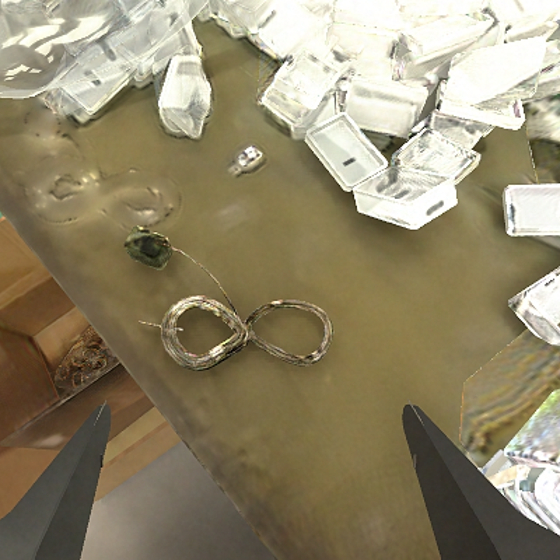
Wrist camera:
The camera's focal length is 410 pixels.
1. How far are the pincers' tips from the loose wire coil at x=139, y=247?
About 2.4 in
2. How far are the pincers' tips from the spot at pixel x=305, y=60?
About 5.0 in
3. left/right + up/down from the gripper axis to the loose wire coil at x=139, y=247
Left: 1.4 in and up: 0.6 in
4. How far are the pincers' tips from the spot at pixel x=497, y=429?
About 2.8 in
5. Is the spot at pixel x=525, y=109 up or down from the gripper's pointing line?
Up
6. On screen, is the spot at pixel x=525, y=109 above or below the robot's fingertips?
Above
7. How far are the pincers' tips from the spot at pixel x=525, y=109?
About 6.1 in
